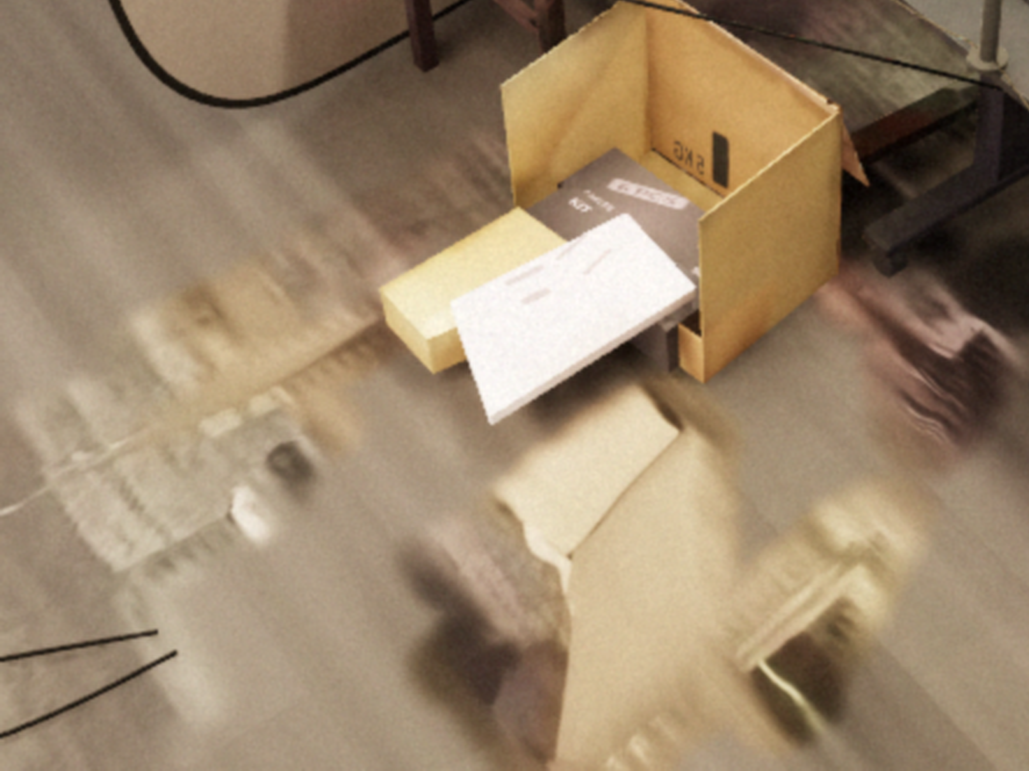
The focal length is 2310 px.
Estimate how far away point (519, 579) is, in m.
3.636
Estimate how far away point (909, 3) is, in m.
3.474
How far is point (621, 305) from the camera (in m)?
3.816
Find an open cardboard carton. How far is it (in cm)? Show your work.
Location: (783, 140)
Edges: (561, 44), (817, 289)
Size in pixels = √((817 − 561)² + (289 − 44)²) = 354 px
Physical size ≈ 60.7 cm
Distance = focal length × physical size ÷ size in pixels = 2310 × 60.7 ÷ 354 = 396.1 cm
